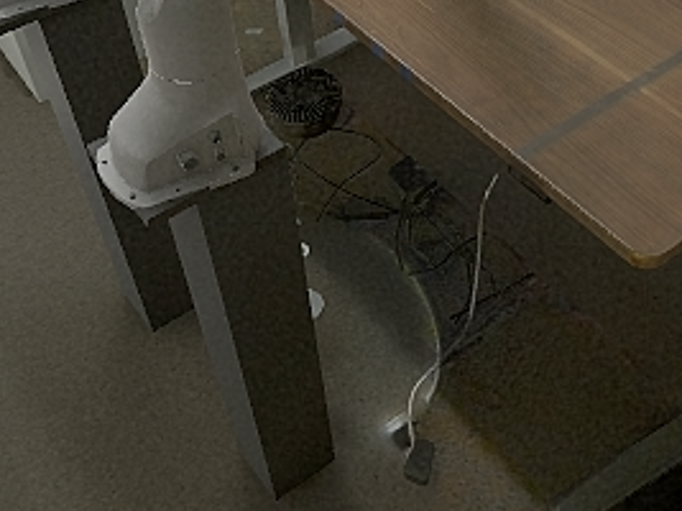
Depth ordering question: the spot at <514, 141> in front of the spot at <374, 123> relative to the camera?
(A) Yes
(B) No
(A) Yes

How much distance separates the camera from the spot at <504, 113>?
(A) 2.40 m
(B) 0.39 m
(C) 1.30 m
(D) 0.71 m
(C) 1.30 m

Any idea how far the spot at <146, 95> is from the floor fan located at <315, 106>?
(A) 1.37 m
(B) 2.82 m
(A) 1.37 m

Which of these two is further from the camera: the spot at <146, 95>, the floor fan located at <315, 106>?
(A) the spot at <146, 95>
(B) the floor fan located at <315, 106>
(B) the floor fan located at <315, 106>

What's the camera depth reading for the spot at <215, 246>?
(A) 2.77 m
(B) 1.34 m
(B) 1.34 m

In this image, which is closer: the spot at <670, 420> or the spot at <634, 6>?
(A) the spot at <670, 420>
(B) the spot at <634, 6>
(B) the spot at <634, 6>

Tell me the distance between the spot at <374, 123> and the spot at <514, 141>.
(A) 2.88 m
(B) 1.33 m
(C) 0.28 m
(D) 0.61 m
(B) 1.33 m

